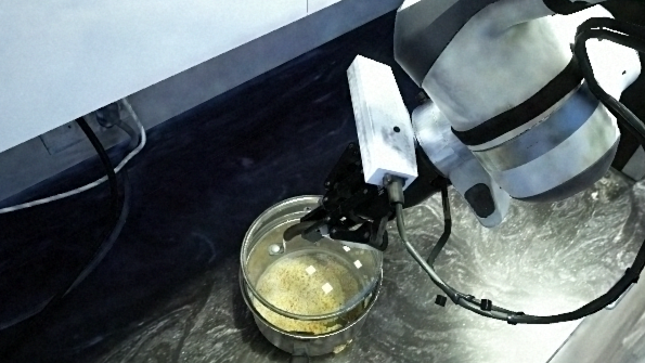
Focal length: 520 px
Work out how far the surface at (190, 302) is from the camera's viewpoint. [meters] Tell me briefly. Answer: About 0.727 meters.
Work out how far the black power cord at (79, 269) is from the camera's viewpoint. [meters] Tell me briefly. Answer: About 0.716 meters.
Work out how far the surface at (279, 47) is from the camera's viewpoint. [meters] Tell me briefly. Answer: About 0.858 meters.
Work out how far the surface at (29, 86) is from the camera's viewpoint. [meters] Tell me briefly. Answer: About 0.275 meters.
